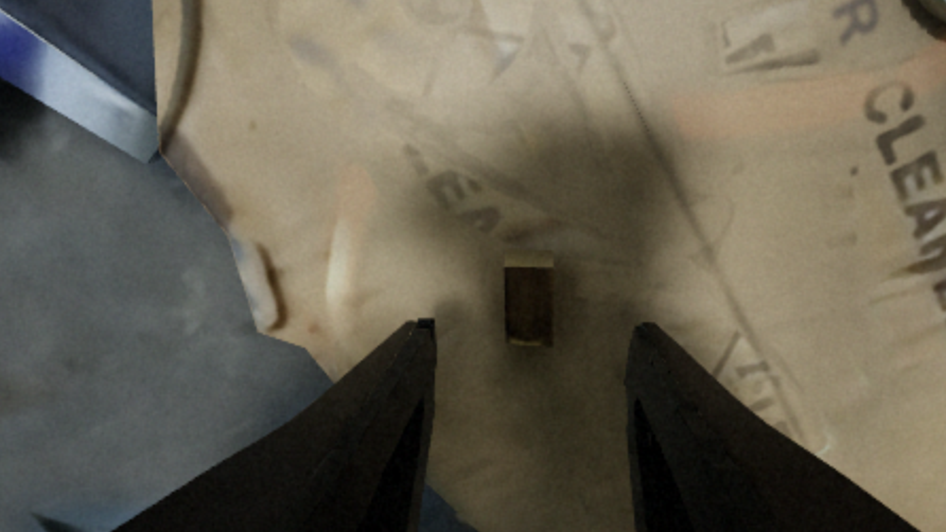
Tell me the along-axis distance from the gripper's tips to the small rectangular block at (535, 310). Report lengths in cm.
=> 1.5 cm in the pointing direction.
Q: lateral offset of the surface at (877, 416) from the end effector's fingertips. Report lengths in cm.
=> Around 9.0 cm to the right.
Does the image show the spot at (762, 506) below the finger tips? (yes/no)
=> Yes.
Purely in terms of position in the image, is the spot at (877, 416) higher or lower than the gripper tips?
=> In the image, the spot at (877, 416) appears lower than the gripper tips.
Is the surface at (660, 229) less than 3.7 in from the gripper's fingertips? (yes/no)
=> yes
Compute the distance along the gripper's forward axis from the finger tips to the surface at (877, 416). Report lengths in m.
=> Approximately 0.017 m.
